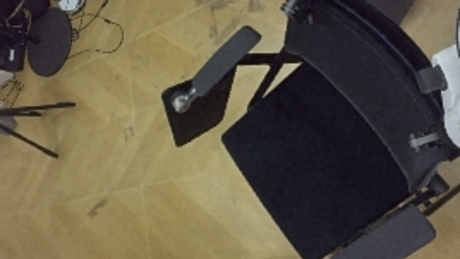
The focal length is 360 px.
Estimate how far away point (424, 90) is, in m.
0.42
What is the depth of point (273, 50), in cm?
153.8
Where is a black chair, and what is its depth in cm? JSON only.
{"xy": [311, 162], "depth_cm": 95.2}
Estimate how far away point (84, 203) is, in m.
2.09
